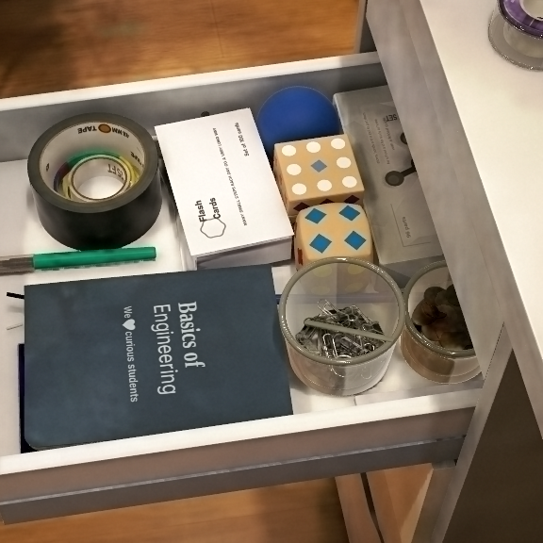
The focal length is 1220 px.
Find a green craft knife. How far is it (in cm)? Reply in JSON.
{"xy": [41, 264], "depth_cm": 90.8}
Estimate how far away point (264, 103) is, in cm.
94.2
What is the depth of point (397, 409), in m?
0.771
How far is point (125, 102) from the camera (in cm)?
94.3
